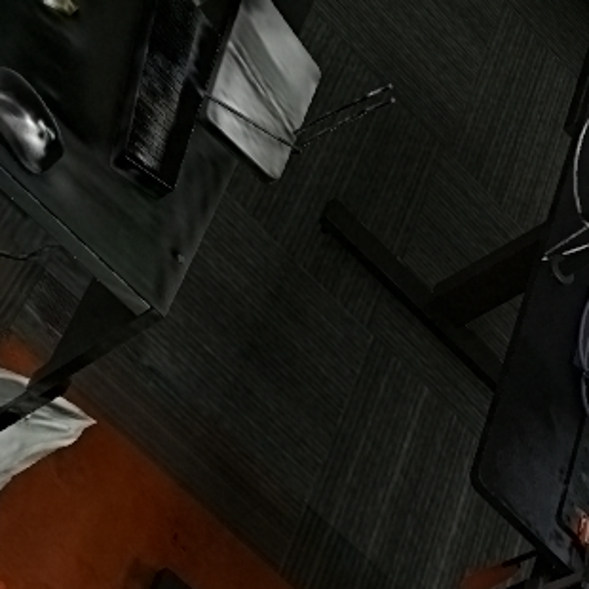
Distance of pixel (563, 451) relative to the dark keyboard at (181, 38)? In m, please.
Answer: 0.75 metres
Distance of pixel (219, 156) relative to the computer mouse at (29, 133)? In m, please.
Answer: 0.31 metres
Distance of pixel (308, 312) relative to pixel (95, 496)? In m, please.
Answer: 0.68 metres
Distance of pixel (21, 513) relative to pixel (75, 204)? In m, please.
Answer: 0.87 metres
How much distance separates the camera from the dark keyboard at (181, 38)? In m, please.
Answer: 2.15 metres
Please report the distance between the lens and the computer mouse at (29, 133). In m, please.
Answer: 1.91 metres
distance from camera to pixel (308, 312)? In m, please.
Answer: 3.34 metres
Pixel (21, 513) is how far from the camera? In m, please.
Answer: 2.70 metres
